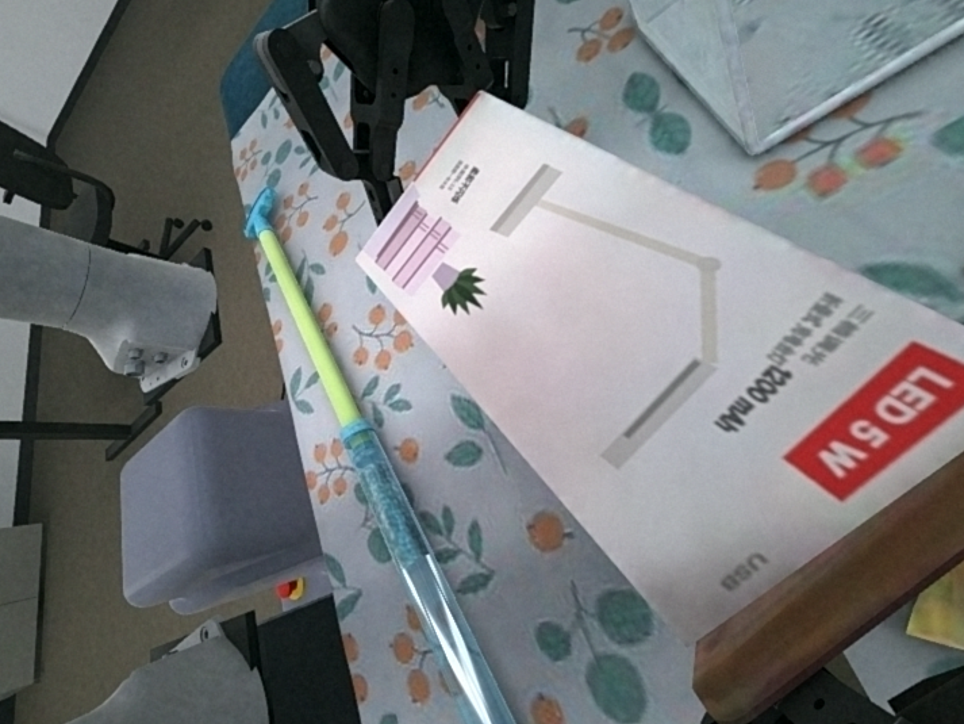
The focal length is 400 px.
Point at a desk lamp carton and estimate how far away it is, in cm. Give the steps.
Location: (792, 493)
Endpoints: (565, 131), (923, 591)
Size in the image = sqrt((923 - 565)^2 + (591 - 131)^2) = 583 px
Physical size: about 16.0 cm
Distance from the camera = focal length * physical size / size in the image = 400 * 16.0 / 583 = 11.0 cm
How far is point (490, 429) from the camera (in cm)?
31.1
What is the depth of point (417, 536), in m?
0.306
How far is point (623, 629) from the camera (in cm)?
24.1
